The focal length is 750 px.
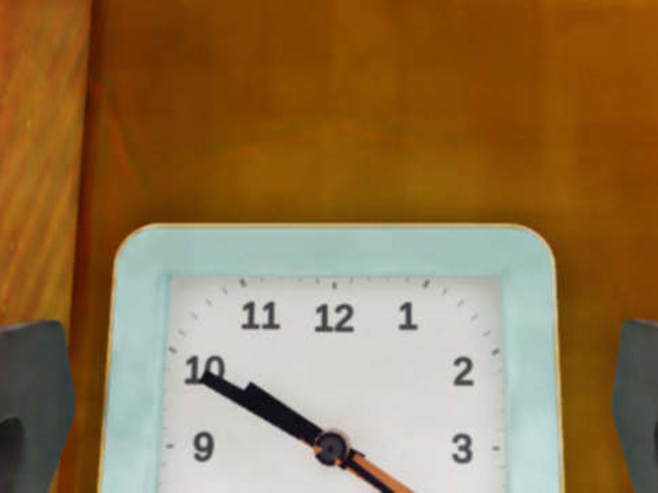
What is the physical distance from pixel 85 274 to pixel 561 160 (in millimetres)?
86

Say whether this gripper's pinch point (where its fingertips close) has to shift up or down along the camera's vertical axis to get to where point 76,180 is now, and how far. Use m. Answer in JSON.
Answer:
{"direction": "up", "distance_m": 0.027}

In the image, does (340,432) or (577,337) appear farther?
(577,337)

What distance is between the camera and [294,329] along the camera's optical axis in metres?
0.10

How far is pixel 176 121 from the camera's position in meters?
0.14

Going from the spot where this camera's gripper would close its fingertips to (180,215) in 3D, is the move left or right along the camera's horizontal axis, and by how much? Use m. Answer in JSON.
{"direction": "left", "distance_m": 0.028}

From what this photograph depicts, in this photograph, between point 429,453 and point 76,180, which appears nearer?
point 429,453

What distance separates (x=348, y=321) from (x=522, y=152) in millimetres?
50

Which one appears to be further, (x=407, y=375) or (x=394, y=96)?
(x=394, y=96)

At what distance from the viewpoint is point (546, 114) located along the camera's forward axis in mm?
133

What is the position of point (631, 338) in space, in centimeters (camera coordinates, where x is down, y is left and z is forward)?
(1.2, -3.8, 9.3)

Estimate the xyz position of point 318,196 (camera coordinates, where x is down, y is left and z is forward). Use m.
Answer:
(-0.009, 0.002, 0.132)

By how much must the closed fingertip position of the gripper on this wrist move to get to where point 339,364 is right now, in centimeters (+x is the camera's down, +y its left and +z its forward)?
(0.0, 0.1, 0.1)

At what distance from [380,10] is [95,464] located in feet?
0.31

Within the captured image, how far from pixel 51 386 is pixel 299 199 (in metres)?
0.05

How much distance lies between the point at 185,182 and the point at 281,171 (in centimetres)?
1.7

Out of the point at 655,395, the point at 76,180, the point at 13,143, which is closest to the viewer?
the point at 655,395

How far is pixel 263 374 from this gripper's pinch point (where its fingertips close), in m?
0.01

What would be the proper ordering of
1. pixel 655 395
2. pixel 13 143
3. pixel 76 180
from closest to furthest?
pixel 655 395, pixel 13 143, pixel 76 180

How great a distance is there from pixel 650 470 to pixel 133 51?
0.361 ft

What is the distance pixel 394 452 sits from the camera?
10.0 cm

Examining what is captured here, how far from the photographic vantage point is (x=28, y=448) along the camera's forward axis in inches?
3.58

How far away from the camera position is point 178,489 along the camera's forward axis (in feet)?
0.33

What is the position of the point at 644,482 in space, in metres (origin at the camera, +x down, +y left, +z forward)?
(0.029, -0.038, 0.089)

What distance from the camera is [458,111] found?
0.13 metres

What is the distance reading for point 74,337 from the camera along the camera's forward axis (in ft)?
0.43

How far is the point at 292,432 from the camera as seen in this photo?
0.10 metres
